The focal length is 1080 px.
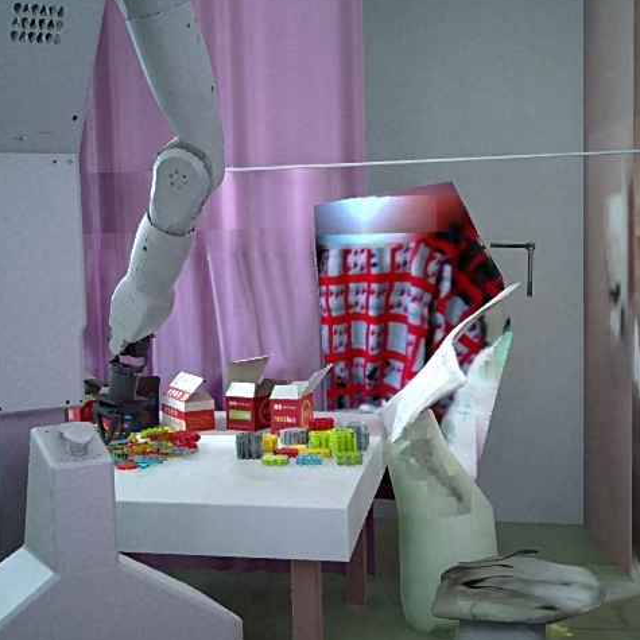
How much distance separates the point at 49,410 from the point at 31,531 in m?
0.21

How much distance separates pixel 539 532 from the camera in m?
3.28

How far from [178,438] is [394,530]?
4.052 ft

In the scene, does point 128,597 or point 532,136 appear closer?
point 128,597

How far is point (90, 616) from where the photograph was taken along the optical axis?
1.46 meters

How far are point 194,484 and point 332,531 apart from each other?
31.8 cm

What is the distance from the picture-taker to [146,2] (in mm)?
1753

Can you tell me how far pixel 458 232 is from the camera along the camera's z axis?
2649mm

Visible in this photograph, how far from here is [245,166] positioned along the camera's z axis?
9.155 ft

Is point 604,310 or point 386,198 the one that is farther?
point 604,310

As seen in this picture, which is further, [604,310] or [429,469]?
[604,310]

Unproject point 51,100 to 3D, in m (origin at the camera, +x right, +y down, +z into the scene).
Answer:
(-0.388, -0.318, 1.572)

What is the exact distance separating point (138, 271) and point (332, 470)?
528 millimetres

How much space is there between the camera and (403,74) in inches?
133.04

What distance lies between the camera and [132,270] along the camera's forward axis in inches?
81.25

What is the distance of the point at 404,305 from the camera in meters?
2.67

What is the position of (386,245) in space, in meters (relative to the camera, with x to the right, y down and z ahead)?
(0.162, -0.182, 2.679)

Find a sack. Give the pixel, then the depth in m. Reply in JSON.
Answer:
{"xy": [430, 540], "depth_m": 2.398}
